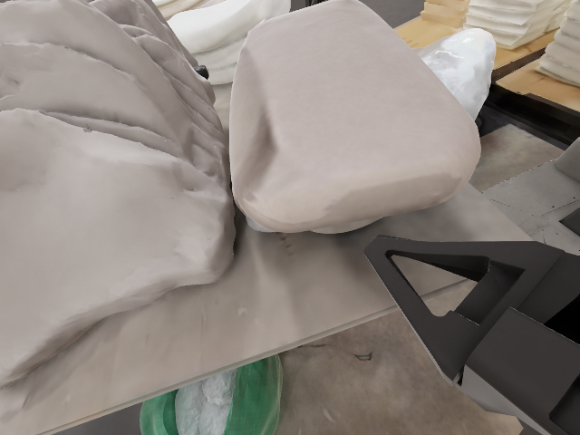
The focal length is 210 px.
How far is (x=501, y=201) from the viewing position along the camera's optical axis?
2.361 ft

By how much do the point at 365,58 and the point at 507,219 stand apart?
0.249m

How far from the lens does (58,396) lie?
0.311 m

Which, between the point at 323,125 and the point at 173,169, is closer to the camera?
the point at 323,125

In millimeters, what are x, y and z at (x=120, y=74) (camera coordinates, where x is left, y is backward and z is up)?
(180, -221, 151)

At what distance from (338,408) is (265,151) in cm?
97.5

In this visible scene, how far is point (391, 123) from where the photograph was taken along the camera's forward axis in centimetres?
16.4

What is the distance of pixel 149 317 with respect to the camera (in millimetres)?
334

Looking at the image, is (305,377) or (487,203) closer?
(487,203)

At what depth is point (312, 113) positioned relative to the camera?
0.611 ft

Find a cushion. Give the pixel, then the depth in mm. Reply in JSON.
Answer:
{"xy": [307, 145], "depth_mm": 172}

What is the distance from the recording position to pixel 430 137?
15.2 centimetres

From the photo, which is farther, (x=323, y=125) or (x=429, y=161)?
(x=323, y=125)

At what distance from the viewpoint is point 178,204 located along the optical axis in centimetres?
23.3

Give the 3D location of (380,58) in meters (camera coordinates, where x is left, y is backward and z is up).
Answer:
(-0.091, -0.210, 0.160)

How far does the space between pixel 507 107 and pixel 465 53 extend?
1.500ft

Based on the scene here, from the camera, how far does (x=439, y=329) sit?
84 mm

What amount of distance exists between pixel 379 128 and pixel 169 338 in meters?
0.376
